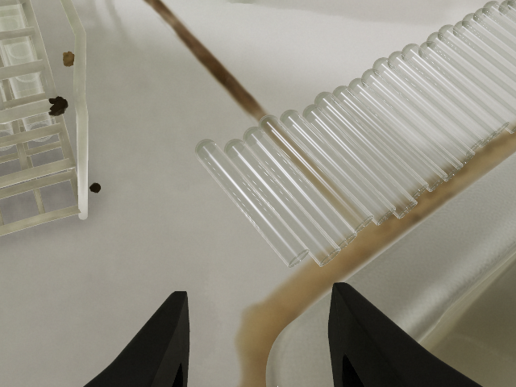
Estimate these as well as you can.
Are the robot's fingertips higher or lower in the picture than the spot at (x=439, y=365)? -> higher
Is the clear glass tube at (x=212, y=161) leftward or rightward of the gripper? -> left
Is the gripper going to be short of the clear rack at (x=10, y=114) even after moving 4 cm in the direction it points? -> yes
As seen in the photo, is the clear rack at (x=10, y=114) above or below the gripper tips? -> above
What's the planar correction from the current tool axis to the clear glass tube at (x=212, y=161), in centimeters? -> left 1.6 and down 2.4
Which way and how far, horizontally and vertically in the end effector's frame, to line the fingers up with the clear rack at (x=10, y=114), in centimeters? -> left 7.3 and up 2.2
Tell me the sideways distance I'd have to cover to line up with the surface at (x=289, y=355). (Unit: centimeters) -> right 1.5
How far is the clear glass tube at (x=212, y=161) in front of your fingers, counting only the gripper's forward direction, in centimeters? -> 12.2
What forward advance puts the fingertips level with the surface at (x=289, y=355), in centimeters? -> 5.4
